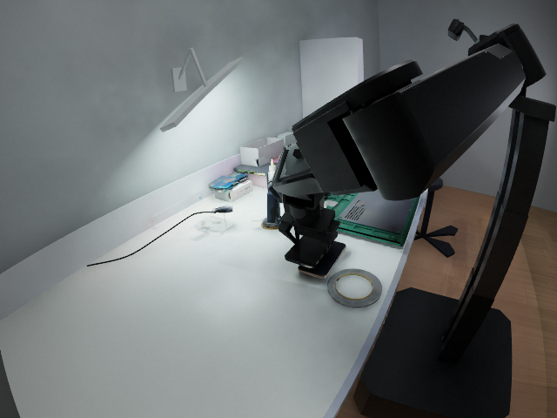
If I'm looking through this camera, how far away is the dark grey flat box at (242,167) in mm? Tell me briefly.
Close to 1100 mm.
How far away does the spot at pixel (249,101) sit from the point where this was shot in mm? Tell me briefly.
Looks like 1108 mm.
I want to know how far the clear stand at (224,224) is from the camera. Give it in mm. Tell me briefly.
About 825 mm from the camera.
